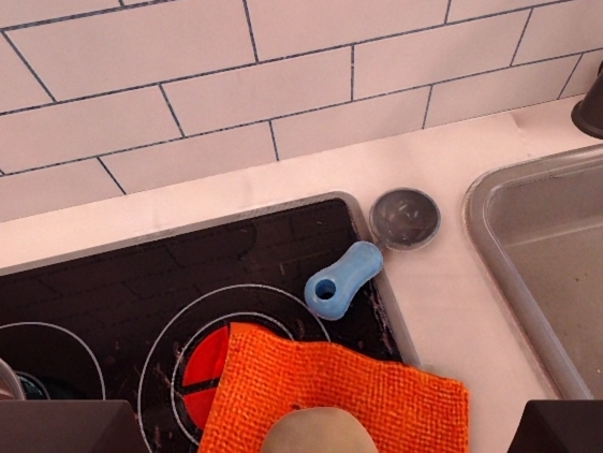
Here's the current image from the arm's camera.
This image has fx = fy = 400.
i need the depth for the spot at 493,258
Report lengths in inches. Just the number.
8.0

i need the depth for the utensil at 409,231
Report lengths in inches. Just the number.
8.7

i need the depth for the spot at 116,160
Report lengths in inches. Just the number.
9.1

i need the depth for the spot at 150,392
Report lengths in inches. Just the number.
7.3

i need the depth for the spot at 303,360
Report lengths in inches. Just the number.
7.2

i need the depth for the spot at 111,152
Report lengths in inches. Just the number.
8.9

